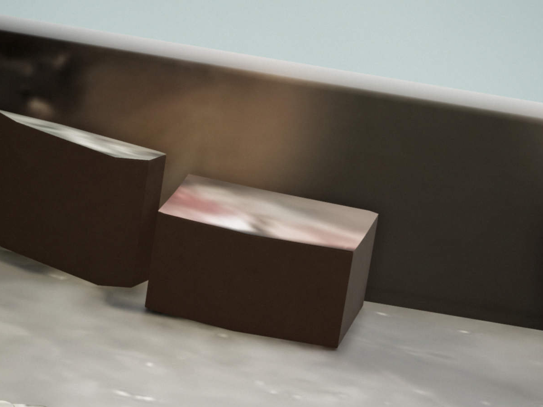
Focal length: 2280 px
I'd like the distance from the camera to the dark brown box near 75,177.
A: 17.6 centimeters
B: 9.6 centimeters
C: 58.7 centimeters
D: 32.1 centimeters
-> C
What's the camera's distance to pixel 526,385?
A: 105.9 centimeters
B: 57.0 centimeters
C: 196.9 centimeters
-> B
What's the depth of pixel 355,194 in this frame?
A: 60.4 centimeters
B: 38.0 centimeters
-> A
